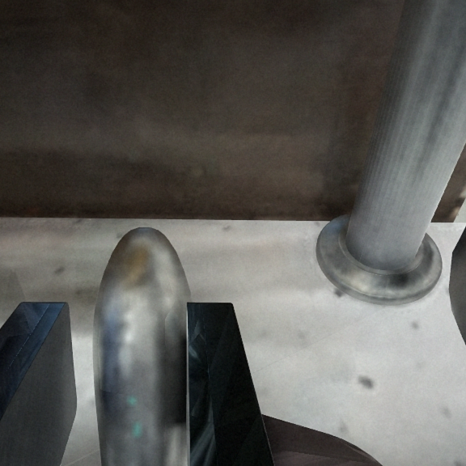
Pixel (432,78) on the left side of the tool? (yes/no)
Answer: No
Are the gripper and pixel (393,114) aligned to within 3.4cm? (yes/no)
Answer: No
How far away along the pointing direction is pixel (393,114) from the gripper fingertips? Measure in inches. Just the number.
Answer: 2.2
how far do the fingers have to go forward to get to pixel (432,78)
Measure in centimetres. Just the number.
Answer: 4.4
